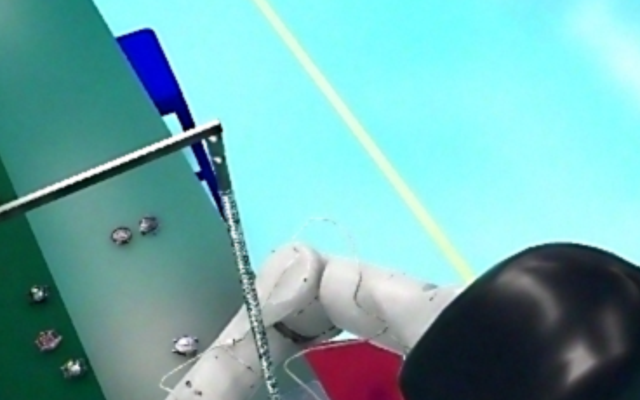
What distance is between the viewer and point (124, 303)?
201.5 cm

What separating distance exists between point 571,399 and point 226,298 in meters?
1.27

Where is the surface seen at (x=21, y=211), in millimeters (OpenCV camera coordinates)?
(-224, 9, 860)

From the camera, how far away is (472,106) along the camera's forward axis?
10.698 ft

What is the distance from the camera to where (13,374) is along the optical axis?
1937 mm

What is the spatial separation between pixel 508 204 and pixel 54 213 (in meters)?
1.30

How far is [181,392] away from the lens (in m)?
1.43

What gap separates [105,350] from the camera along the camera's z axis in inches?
76.81

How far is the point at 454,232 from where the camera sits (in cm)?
295.7

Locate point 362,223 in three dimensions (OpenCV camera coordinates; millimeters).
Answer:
(113, 63, 3009)

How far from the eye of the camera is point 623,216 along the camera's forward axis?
2936 mm

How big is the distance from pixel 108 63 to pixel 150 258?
0.57 metres

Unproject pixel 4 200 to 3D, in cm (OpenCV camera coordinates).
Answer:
(-61.0, 0.3, 221.4)

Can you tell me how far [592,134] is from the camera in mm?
3141

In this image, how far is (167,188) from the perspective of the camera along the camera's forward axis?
86.31 inches

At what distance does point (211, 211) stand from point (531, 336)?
140.3cm

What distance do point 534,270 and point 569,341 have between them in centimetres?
6.3
